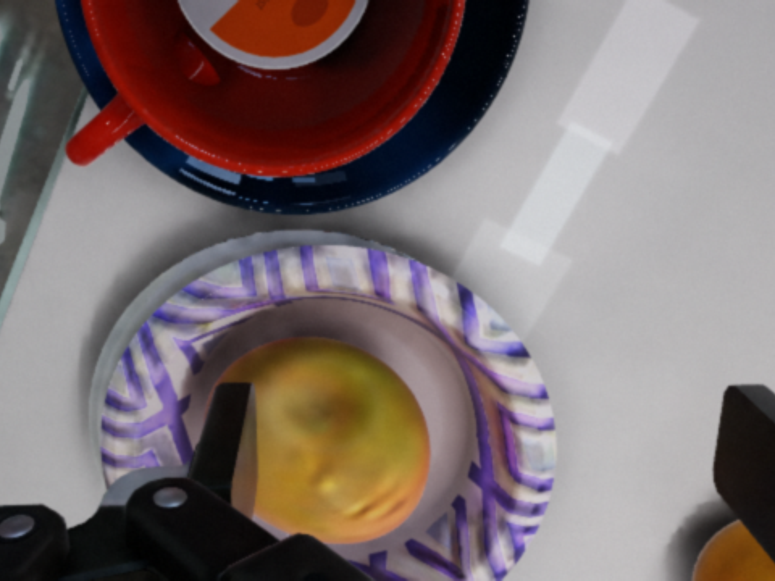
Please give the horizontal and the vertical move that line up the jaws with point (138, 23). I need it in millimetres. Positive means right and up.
-80, 72

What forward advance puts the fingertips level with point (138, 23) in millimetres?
84

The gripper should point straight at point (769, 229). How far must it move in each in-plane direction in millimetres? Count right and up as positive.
121, 4

